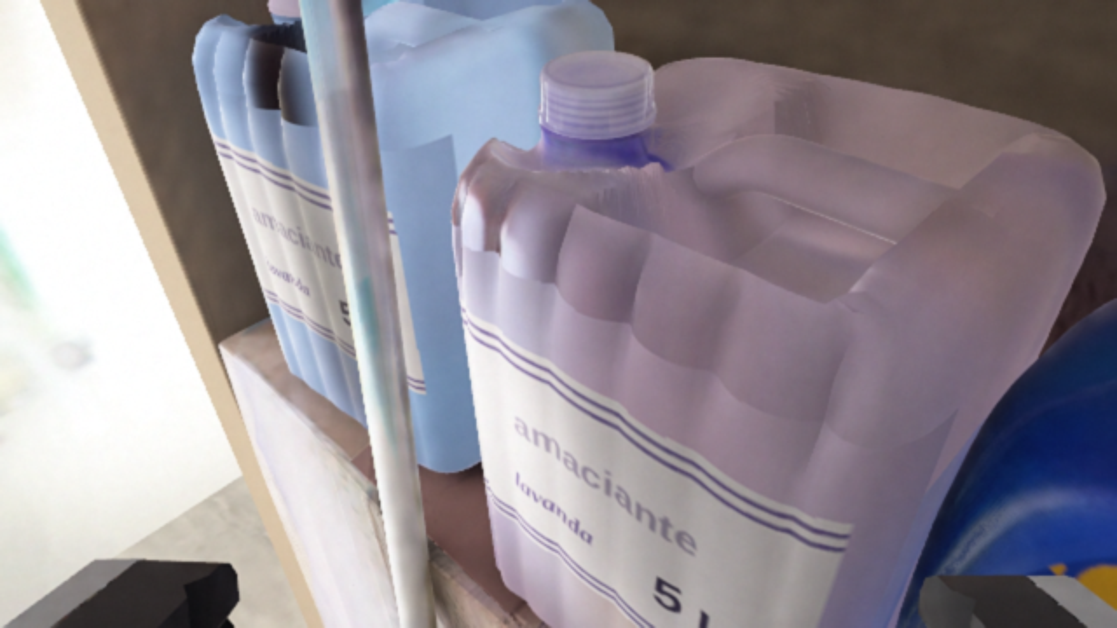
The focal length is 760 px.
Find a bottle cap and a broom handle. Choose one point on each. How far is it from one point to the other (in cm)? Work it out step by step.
Bottle cap: at (627, 109), depth ~ 29.3 cm
Broom handle: at (356, 182), depth ~ 29.2 cm
Difference in the image plane ~ 10.8 cm
Depth difference = 29.3 - 29.2 = 0.1 cm
Straight-line distance = sqrt(difference in the image plane**2 + depth difference**2) = sqrt(10.8**2 + 0.1**2) = 10.8 cm
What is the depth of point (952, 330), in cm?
18.5
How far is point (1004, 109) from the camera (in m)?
0.417
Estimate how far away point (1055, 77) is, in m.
0.394
